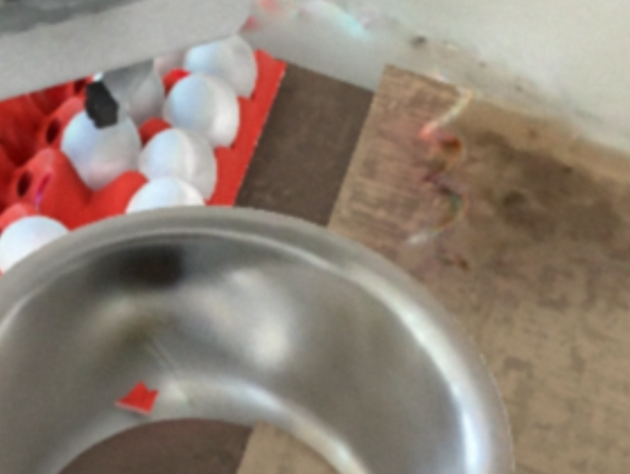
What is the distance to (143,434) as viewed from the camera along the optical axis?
0.754 m

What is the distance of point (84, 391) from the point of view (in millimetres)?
725

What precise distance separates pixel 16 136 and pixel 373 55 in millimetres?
254

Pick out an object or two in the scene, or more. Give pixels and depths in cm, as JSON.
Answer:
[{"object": "large metal pot", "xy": [398, 382], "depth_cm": 69.6}, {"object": "white egg", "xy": [213, 107], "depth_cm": 83.6}]

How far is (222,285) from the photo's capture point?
0.712 meters

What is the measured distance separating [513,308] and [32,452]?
29.6 centimetres

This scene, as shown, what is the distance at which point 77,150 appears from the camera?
2.661 feet

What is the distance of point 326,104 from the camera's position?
37.18 inches

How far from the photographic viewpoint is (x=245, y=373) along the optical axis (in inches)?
29.61

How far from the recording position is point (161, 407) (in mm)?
762

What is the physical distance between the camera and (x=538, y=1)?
0.909m

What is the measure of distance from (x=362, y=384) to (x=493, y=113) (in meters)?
0.303

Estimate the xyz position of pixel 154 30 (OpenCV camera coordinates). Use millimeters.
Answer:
(-73, -94, 664)

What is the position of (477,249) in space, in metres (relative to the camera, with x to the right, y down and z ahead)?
(0.098, 0.007, 0.876)

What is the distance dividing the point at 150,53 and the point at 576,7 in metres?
0.338
